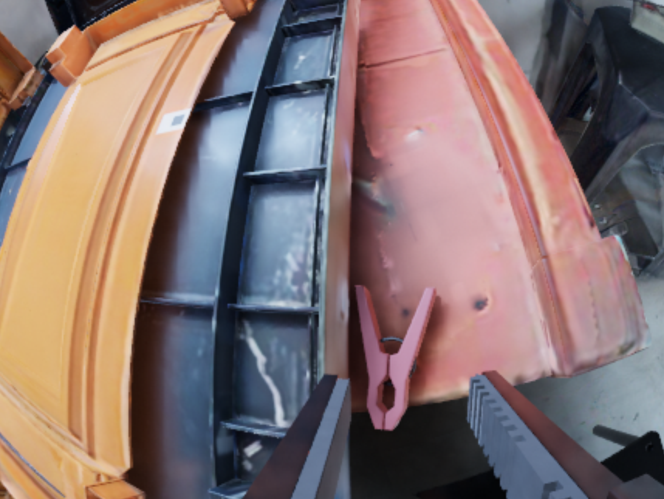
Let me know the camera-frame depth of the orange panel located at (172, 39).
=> Around 0.20m
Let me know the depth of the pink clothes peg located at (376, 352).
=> Around 0.12m
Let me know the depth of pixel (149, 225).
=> Around 0.15m
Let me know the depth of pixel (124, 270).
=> Around 0.14m
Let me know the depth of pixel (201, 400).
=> Around 0.13m
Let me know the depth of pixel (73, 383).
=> Around 0.13m
